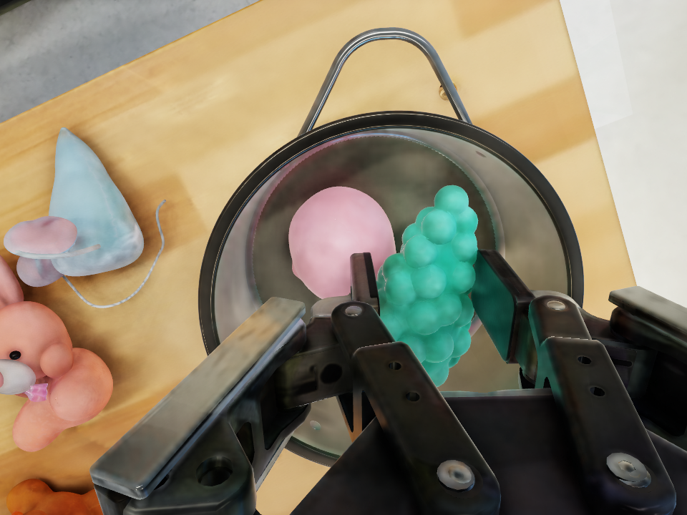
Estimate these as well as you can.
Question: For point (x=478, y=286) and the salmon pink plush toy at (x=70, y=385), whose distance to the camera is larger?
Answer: salmon pink plush toy at (x=70, y=385)

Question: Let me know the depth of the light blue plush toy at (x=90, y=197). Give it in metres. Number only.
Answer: 0.185

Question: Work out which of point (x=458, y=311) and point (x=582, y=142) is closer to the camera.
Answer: point (x=458, y=311)

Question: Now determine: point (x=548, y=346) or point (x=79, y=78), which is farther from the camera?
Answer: point (x=79, y=78)

